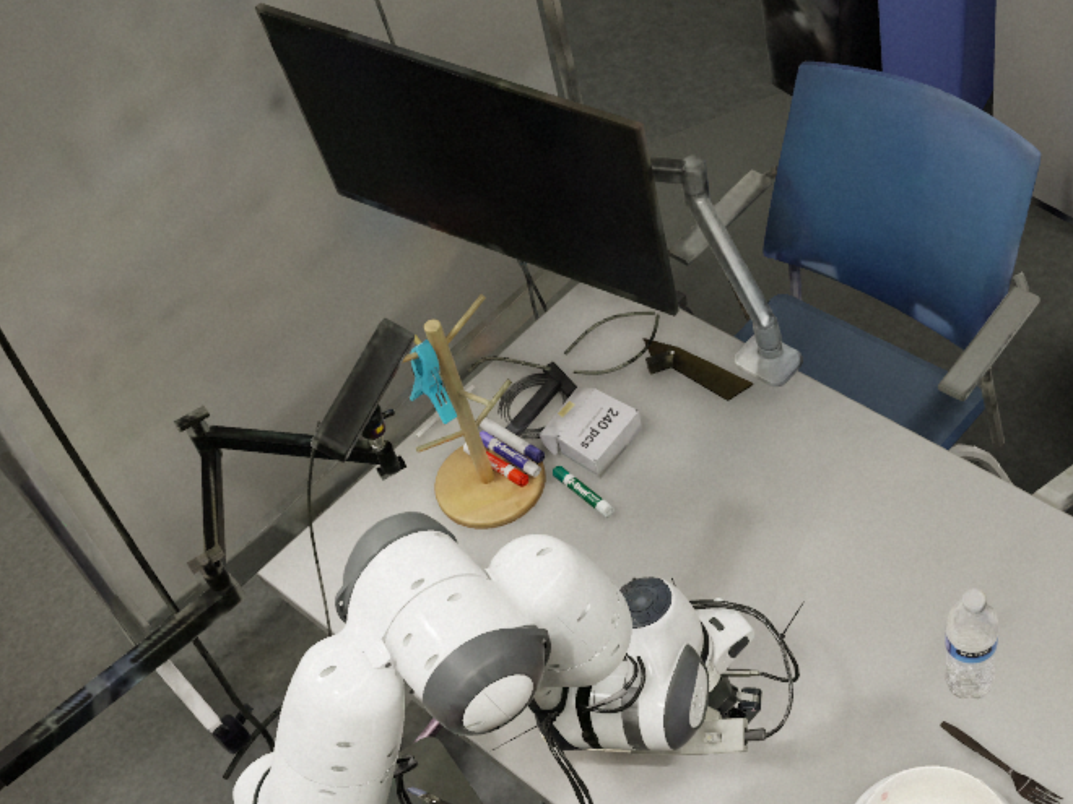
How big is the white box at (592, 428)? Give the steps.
True size ≈ 11.3 cm
Opposite edges: (569, 458), (616, 399)
Apparent size = √((616 - 569)² + (458 - 399)²) = 75 px
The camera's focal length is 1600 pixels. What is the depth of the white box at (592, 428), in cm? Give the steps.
Distance = focal length × true size / apparent size = 1600 × 11.3 / 75 = 241.1 cm
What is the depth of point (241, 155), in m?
2.699
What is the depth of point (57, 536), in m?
2.751
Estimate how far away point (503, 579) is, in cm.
141.4
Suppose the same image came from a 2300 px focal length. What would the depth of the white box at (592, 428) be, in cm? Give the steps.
Distance = focal length × true size / apparent size = 2300 × 11.3 / 75 = 346.5 cm
